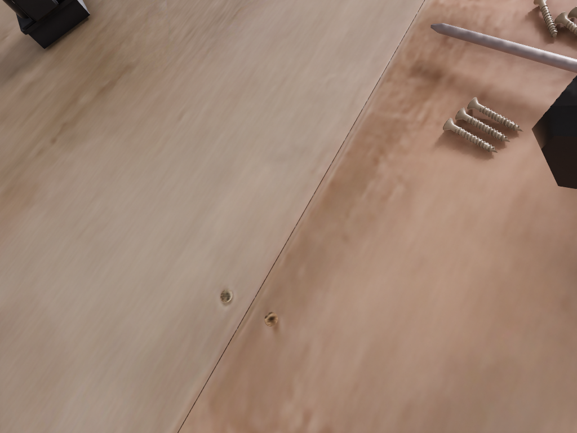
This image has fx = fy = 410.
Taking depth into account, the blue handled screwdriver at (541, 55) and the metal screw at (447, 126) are 5.5 cm apart.
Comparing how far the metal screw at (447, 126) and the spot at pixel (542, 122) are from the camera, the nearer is the spot at pixel (542, 122).
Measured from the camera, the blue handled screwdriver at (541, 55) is 20.3 cm away.
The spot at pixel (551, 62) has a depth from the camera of 20.1 cm.
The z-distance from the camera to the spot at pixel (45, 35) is 40.8 cm.
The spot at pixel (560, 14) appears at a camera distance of 21.9 cm.
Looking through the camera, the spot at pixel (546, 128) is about 11.4 cm away.
